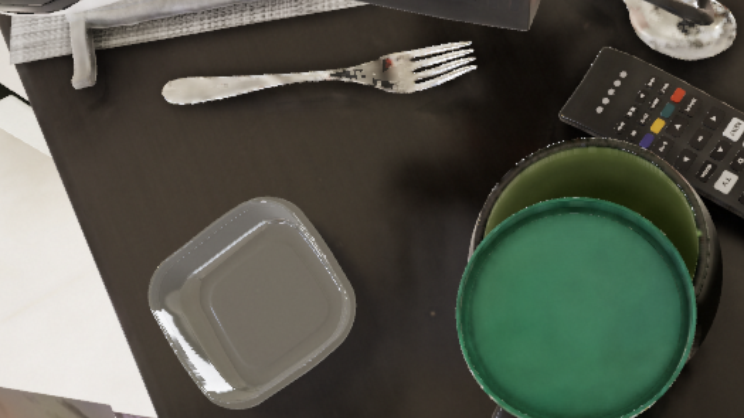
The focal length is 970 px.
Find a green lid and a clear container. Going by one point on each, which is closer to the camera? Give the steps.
Green lid: at (532, 328), depth ≈ 36.0 cm
Clear container: at (258, 318), depth ≈ 50.2 cm
Depths: 36.0 < 50.2
Closer to the camera: green lid
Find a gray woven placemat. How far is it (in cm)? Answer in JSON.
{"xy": [214, 17], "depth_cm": 53.7}
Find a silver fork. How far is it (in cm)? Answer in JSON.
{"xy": [390, 78], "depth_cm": 50.8}
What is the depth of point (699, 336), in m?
0.381
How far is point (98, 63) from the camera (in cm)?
55.2
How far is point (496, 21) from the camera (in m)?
0.347
